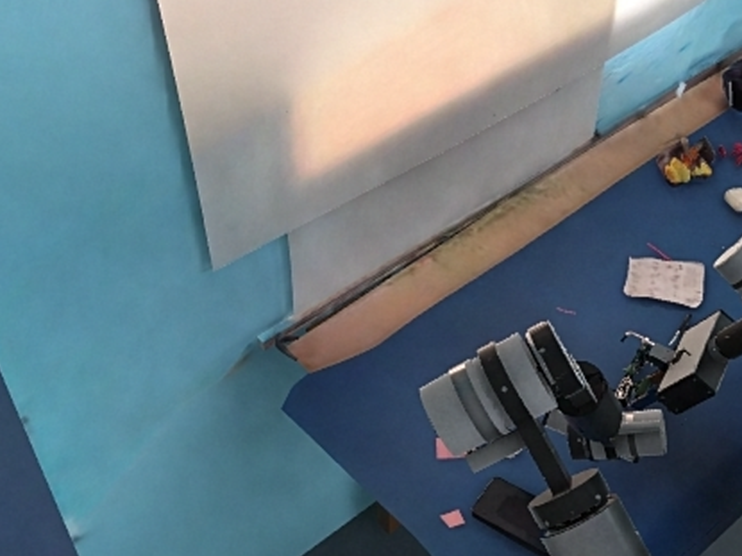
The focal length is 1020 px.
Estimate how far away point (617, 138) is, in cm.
216.3
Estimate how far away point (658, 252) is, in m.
1.906
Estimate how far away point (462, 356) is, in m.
1.725
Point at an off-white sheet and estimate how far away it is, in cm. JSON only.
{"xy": [667, 281], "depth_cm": 184.1}
